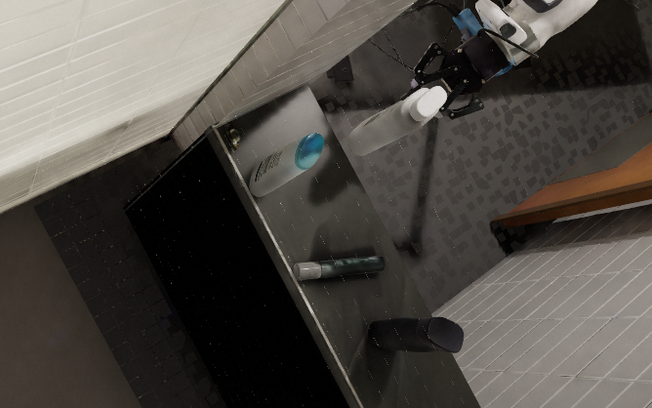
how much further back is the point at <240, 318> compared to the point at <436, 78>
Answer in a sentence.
In this image, the point at <240, 318> is behind the point at <436, 78> by roughly 1.4 ft.
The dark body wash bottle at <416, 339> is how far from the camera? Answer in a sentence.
As far as I can tell, the dark body wash bottle at <416, 339> is 3.9 ft from the camera.
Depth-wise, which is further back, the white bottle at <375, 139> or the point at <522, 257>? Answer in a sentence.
Comparing how far the white bottle at <375, 139> and the point at <522, 257> are from the camera, the farther is the point at <522, 257>.
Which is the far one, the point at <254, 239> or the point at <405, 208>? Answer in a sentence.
Of the point at <254, 239> and the point at <405, 208>, the more distant from the viewpoint is the point at <405, 208>.
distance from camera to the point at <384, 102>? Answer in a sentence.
The scene depth at the point at <384, 102> is 8.3 ft.
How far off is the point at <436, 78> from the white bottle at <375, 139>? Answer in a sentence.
The white bottle at <375, 139> and the point at <436, 78> sit about 0.5 ft from each other.
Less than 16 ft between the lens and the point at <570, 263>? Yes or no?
Yes.
